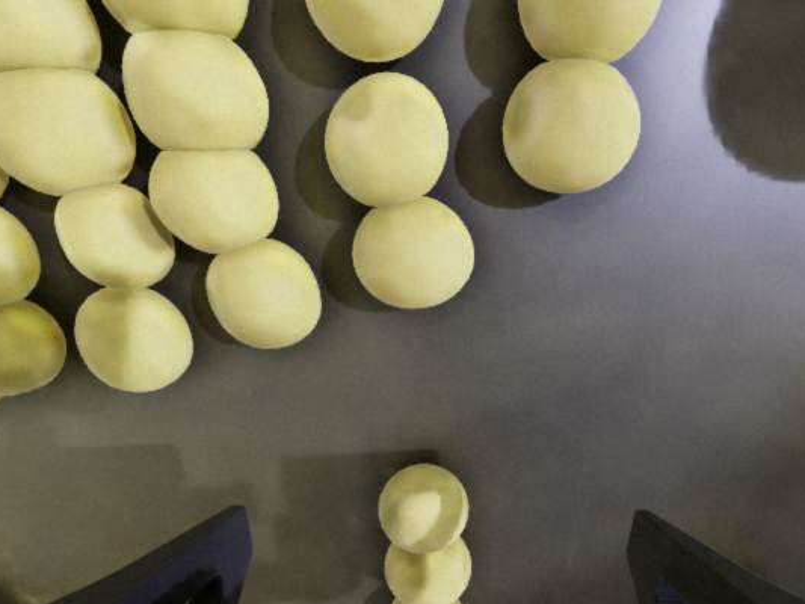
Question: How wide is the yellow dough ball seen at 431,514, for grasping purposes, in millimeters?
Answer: 31

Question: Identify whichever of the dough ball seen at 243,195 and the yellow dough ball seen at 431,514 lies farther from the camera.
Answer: yellow dough ball

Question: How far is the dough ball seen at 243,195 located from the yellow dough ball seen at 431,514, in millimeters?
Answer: 112

